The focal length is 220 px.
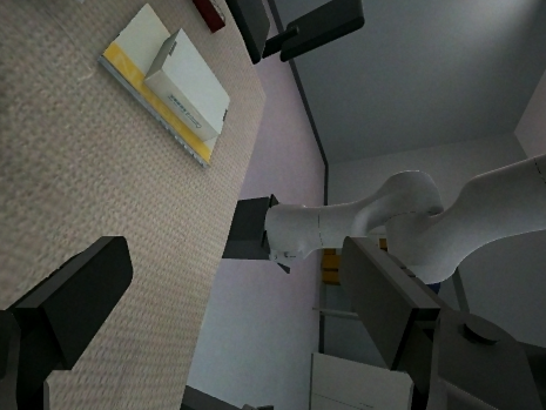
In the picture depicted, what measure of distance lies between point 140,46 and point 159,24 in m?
0.066

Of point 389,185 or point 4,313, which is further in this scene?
point 389,185

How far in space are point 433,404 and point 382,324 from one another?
0.030 meters

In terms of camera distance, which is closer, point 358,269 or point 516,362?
point 516,362

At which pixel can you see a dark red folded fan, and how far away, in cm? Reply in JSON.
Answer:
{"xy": [203, 5], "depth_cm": 41.7}

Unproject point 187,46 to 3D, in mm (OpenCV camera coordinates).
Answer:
(-133, -233, 314)

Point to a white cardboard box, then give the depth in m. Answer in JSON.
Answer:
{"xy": [177, 56], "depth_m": 0.295}

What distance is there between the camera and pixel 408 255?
47.8 centimetres

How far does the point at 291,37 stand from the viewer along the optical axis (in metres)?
1.294

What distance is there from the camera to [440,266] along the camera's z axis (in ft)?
1.493

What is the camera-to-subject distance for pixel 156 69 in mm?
273

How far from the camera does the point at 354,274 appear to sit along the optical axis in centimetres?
8.4

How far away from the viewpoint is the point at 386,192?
21.58 inches

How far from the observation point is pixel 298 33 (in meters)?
1.287

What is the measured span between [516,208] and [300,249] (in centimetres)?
37.7

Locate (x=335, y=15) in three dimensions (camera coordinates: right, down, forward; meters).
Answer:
(0.285, -0.971, 1.212)

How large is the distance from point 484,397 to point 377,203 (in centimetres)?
53.8

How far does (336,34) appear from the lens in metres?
1.149

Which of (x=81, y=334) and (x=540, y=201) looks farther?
(x=540, y=201)
